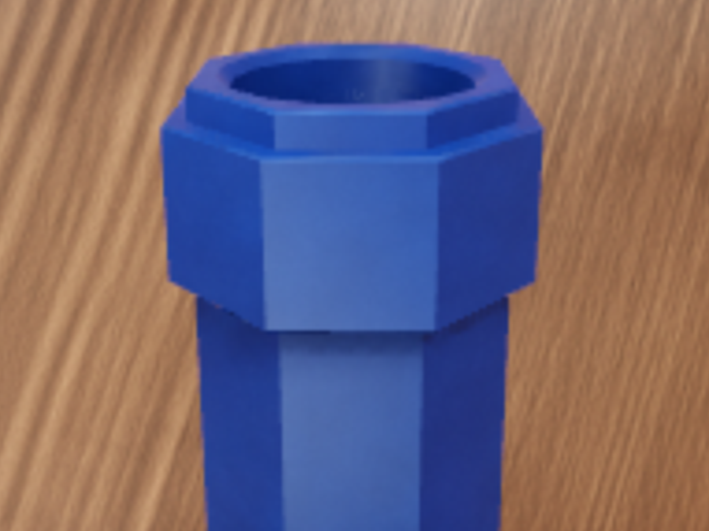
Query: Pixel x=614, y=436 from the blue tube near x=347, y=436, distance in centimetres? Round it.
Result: 15
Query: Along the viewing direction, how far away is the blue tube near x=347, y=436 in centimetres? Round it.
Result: 8
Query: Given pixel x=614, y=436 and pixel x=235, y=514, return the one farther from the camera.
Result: pixel x=614, y=436
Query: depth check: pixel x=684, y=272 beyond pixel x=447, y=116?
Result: yep
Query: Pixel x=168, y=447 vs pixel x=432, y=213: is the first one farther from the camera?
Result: yep
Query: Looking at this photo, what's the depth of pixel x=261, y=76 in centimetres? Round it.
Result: 9
